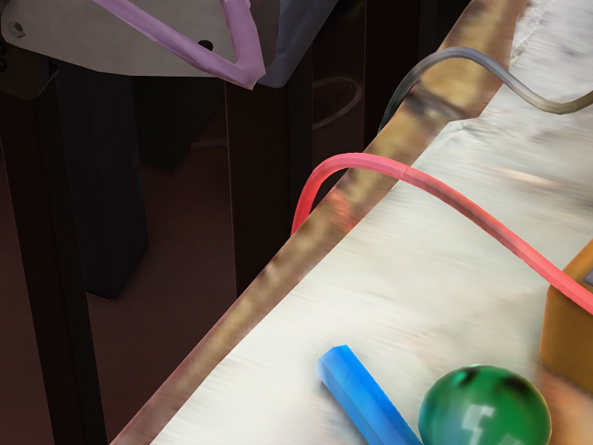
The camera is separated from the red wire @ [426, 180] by 42cm.
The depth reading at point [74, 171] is 136cm.
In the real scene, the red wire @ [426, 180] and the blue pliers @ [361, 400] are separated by 5cm, point to point.
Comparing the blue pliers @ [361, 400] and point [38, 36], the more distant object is point [38, 36].
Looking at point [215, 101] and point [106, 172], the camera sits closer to point [106, 172].
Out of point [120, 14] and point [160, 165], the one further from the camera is point [160, 165].
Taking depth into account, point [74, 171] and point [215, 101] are 24cm apart.
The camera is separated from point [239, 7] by 49cm.
